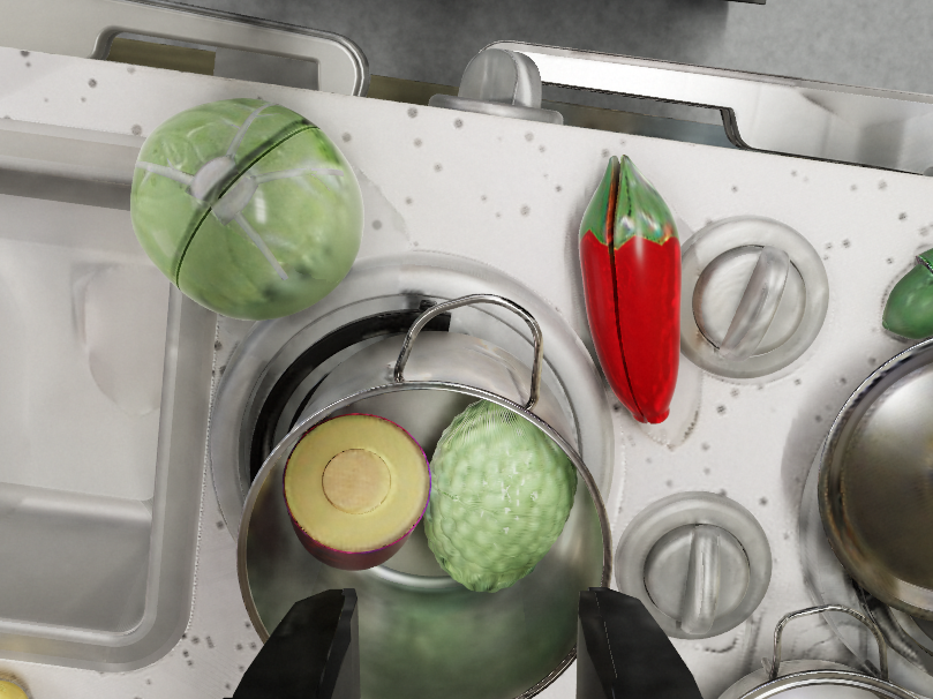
The Euclidean distance from the gripper fingertips to the green cabbage @ x=275, y=220 is 11 centimetres.
In image space, the end effector points at point x=904, y=195 after moving up.
The gap between the jaw tips and point x=556, y=472 is about 7 centimetres.
The side-to-side move that centers the gripper on point x=904, y=195 is 14 centimetres to the right.
For the fingertips to be even with point x=904, y=195, the arm must advance 12 centimetres.
